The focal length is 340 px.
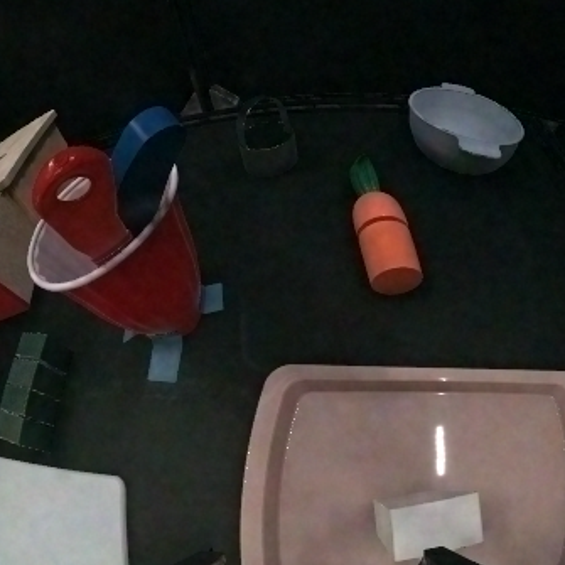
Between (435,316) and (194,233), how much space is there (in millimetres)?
212

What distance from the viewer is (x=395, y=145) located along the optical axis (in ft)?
1.084

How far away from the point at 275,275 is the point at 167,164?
0.141 m

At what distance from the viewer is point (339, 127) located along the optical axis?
362 millimetres

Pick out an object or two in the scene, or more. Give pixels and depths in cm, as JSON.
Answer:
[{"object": "green sushi slice", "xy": [4, 429], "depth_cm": 17.8}, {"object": "orange carrot", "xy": [366, 209], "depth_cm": 23.1}, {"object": "light blue bowl", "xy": [471, 118], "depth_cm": 32.0}]

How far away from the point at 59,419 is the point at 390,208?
302 millimetres

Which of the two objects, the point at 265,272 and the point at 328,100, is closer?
the point at 265,272

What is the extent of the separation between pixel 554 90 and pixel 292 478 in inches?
21.01

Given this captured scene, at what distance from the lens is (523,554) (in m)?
0.112

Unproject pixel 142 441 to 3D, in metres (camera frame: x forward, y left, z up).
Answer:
(0.198, 0.098, -0.104)

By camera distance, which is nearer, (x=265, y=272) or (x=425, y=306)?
(x=425, y=306)

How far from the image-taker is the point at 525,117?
33.1 centimetres

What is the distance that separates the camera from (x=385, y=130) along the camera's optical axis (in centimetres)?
35.0

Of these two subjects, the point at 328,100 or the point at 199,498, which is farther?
the point at 328,100

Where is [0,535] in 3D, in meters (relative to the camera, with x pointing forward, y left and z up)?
(0.158, 0.254, -0.198)

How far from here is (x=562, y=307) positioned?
0.200 m

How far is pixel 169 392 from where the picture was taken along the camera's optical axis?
21.6 cm

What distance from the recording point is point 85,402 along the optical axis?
221mm
